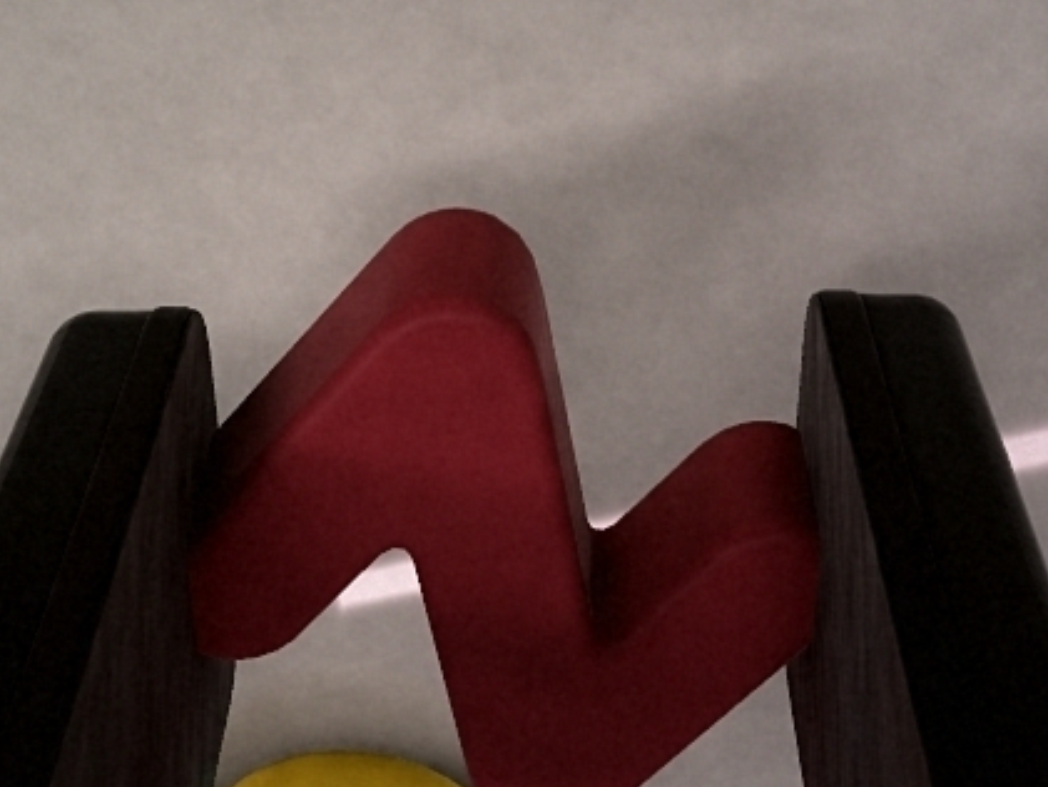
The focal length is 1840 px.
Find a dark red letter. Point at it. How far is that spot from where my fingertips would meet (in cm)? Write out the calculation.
Where the fingertips would meet: pixel (507, 473), depth ≈ 8.8 cm
Dark red letter: pixel (670, 598), depth ≈ 8.0 cm
Forward = object depth − fingertip depth = 8.0 − 8.8 = -0.8 cm
Right of the fingertips ≈ 0.7 cm
Down from the fingertips ≈ 0.4 cm
Total distance = √(forward² + right² + down²) = √((-0.8)² + 0.7² + 0.4²) = 1.1 cm
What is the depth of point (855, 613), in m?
0.07
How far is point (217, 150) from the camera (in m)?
0.11
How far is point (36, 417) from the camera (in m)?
0.07
